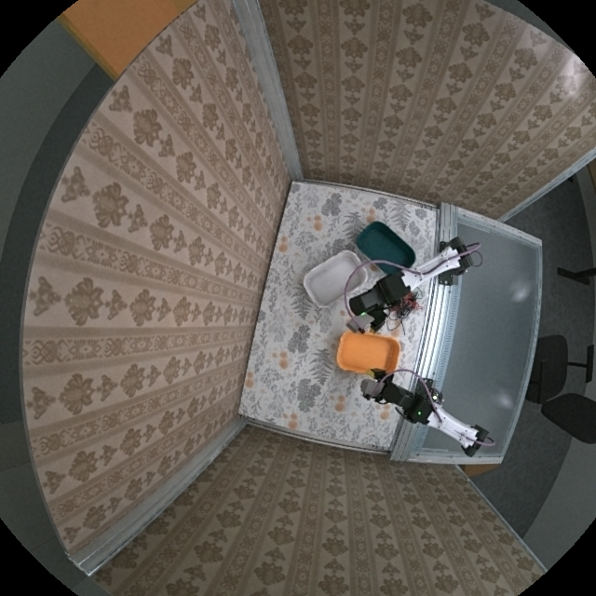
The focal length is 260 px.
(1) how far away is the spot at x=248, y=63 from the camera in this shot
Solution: The camera is 47.1 cm from the spot at x=248, y=63.
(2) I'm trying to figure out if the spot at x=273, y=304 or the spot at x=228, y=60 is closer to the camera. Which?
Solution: Closer: the spot at x=228, y=60
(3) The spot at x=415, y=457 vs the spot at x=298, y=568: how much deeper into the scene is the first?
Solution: About 59.4 cm further away.
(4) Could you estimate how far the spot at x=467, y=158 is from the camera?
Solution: 68.9 cm from the camera.
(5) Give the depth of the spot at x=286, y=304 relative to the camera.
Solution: Depth: 107.9 cm.
